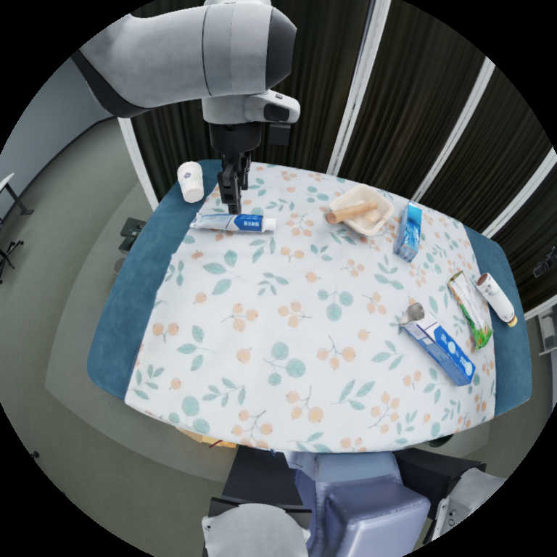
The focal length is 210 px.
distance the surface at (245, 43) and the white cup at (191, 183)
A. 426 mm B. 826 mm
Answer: A
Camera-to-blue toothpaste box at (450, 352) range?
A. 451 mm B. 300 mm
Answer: B
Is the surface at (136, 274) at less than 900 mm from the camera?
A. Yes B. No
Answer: A
